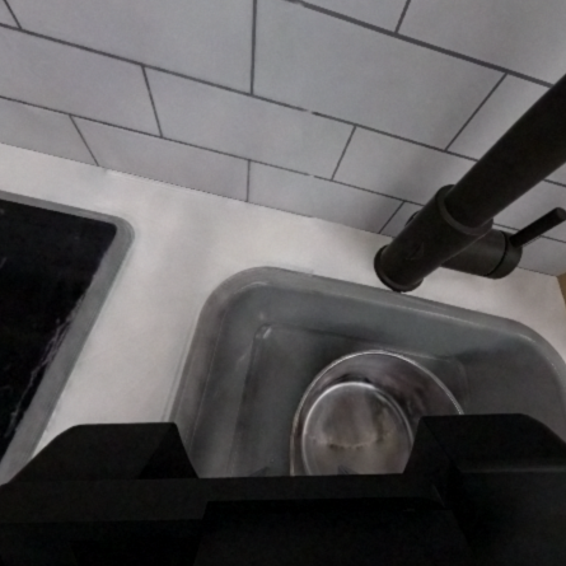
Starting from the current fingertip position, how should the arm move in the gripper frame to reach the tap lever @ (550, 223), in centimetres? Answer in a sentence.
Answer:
Relative to the jaws and in their own frame, the tap lever @ (550, 223) is 12.0 cm to the right, 12.0 cm up and 3.3 cm forward.
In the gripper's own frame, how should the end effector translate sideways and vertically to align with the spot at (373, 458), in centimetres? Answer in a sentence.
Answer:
The sideways and vertical offset from the gripper's axis to the spot at (373, 458) is 5.1 cm to the right and 4.8 cm down.
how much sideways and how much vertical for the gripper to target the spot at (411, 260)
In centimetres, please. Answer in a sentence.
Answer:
In the wrist camera view, aligning the jaws with the spot at (411, 260) takes a move of 6.3 cm to the right and 9.7 cm up.
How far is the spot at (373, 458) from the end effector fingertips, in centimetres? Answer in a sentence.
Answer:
The Euclidean distance from the gripper fingertips to the spot at (373, 458) is 8.8 cm.
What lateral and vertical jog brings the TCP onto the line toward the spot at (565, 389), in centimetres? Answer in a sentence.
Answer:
In the wrist camera view, aligning the jaws with the spot at (565, 389) takes a move of 16.9 cm to the right and 1.4 cm up.
